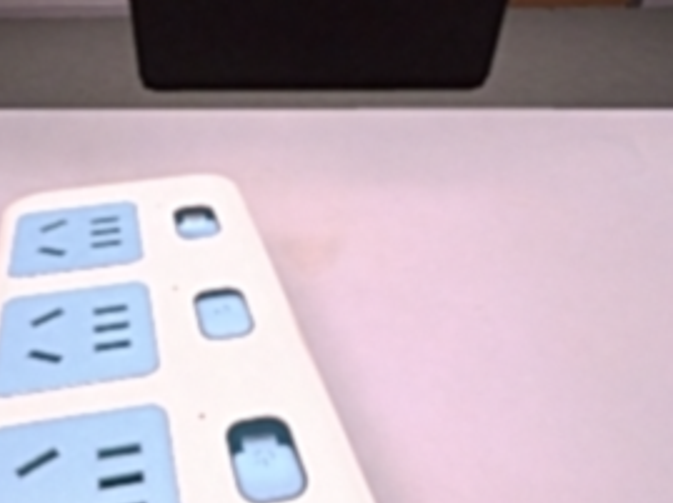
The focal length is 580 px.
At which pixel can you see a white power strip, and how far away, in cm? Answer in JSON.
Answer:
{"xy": [171, 499], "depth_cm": 8.4}

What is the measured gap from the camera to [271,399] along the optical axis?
10.6cm

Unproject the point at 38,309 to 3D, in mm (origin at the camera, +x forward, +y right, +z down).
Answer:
(122, -68, 13)

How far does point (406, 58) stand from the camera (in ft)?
2.575

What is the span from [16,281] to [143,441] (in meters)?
0.063

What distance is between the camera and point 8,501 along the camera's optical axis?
0.079m

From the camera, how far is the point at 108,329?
12.1 cm

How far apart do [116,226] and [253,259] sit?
0.134 feet

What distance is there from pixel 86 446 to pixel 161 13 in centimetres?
73.5

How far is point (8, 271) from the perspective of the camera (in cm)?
13.3

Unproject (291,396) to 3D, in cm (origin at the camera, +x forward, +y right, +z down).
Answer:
(10.7, -0.9, 2.8)

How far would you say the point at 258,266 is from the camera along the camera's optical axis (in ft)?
0.471

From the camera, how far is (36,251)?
0.464 ft

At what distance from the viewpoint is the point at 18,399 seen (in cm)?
9.9
